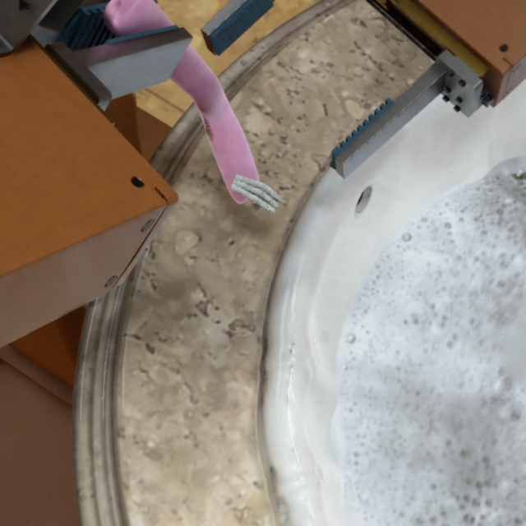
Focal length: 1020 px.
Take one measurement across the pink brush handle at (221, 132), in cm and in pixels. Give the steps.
Actual size ≈ 1.8 cm
Endpoints: (208, 140), (239, 124)
Size in pixels = √((239 − 208)² + (140 − 124)²) = 35 px
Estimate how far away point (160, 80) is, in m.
0.396
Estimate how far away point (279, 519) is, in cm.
59.7
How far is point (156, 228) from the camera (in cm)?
30.9
